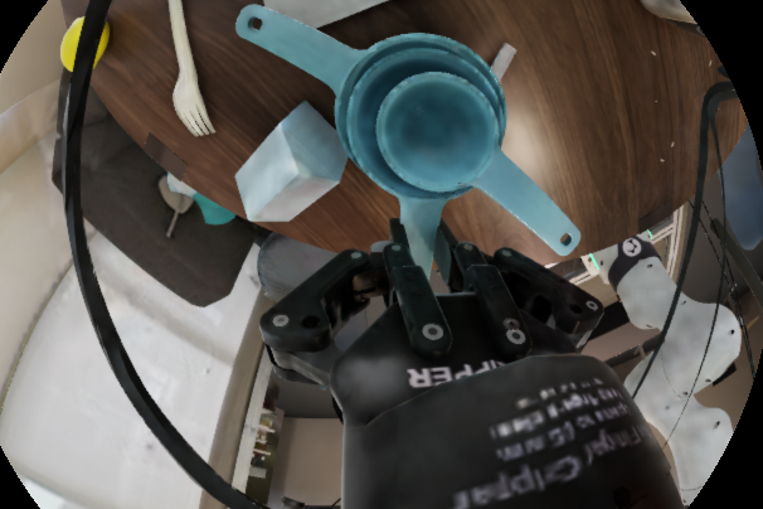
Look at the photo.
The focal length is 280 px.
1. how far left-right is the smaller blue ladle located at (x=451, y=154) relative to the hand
Right 2.1cm.
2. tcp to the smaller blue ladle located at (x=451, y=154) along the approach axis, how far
0.9cm.
